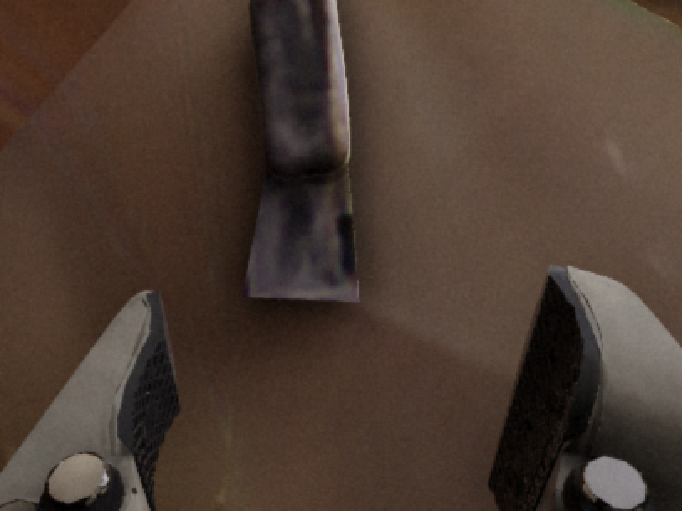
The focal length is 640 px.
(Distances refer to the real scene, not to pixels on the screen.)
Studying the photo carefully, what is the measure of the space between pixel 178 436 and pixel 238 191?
0.071 m

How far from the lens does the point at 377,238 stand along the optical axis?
0.586ft

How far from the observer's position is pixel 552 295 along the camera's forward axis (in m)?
0.097

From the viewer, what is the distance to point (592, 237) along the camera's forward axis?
0.561 ft

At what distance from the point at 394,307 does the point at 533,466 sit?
71mm

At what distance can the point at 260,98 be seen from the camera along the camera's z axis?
0.178 meters

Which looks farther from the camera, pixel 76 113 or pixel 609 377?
pixel 76 113

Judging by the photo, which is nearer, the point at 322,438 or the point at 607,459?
the point at 607,459

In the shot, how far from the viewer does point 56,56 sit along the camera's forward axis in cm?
19.6

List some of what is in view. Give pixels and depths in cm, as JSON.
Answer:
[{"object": "small dark scraper", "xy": [290, 79], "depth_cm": 17.7}]

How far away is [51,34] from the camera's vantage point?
19.0cm

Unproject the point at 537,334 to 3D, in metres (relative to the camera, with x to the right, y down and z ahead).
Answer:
(0.032, 0.013, 0.104)

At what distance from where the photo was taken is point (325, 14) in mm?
181

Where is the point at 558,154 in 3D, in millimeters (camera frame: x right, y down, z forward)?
(60, -28, 177)

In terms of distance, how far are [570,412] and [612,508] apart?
0.54 inches

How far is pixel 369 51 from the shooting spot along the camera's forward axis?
0.192 m

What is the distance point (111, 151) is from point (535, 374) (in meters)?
0.146

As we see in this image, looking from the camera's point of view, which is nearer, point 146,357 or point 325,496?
point 146,357
